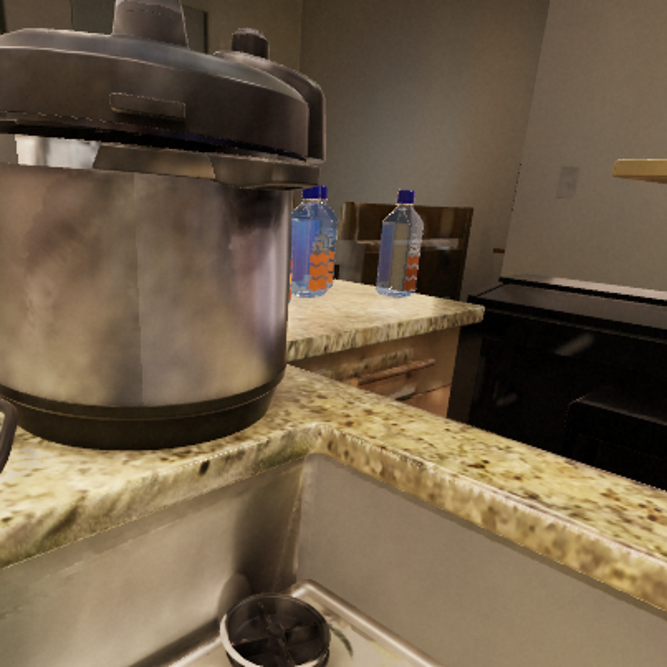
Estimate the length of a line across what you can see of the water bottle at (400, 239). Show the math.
Physical size ~ 16.4 cm
Opposite edges: (393, 297), (405, 203)
Size in pixels = sqrt((405 - 393)**2 + (297 - 203)**2) = 95 px
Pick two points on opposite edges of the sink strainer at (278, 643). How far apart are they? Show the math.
Physical size ~ 7.5 cm
Opposite edges: (222, 643), (328, 643)
Size in pixels = 328 - 222 = 106 px
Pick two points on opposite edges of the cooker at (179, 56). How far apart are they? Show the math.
Physical size ~ 17.8 cm
Opposite edges: (5, 33), (301, 73)
Size in pixels = sqrt((301 - 5)**2 + (73 - 33)**2) = 299 px
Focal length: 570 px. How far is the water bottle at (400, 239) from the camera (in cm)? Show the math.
Depth = focal length * physical size / size in pixels = 570 * 16.4 / 95 = 98.4 cm
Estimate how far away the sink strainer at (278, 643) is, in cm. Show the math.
Depth = focal length * physical size / size in pixels = 570 * 7.5 / 106 = 40.3 cm
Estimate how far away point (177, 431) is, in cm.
38.6
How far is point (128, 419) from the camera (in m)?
0.368
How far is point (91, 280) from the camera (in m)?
0.331
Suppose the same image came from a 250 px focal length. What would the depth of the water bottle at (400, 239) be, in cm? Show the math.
Depth = focal length * physical size / size in pixels = 250 * 16.4 / 95 = 43.2 cm
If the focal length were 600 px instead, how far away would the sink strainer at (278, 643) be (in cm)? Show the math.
Depth = focal length * physical size / size in pixels = 600 * 7.5 / 106 = 42.5 cm
